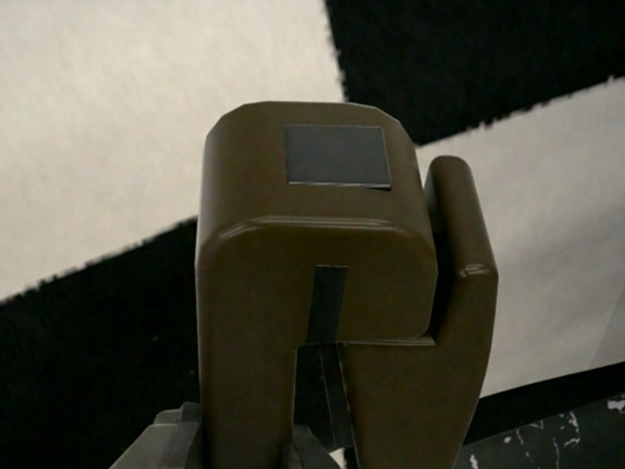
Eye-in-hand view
> I want to know how far the dark brown stapler at (286, 186) is from the camera. Answer in a sentence.
In camera coordinates, the dark brown stapler at (286, 186) has a depth of 9.7 cm.
> Teleop here, how wide is the dark brown stapler at (286, 186) so I can set the jaws? Answer in a sentence.
The span of the dark brown stapler at (286, 186) from edge to edge is 3.9 cm.
